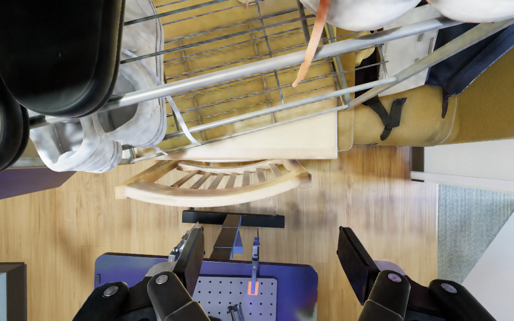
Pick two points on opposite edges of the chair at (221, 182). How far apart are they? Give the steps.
True size ≈ 45.5 cm
Edge pixels: (118, 184), (312, 182)
Size in pixels = √((312 − 118)² + (184 − 182)²) = 194 px
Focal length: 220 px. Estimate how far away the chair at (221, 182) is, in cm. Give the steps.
Depth = focal length × true size ÷ size in pixels = 220 × 45.5 ÷ 194 = 51.6 cm
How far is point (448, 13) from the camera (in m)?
0.172
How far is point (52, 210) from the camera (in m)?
1.342
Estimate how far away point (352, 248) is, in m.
0.118
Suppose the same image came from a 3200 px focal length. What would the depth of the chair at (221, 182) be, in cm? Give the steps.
Depth = focal length × true size ÷ size in pixels = 3200 × 45.5 ÷ 194 = 750.5 cm
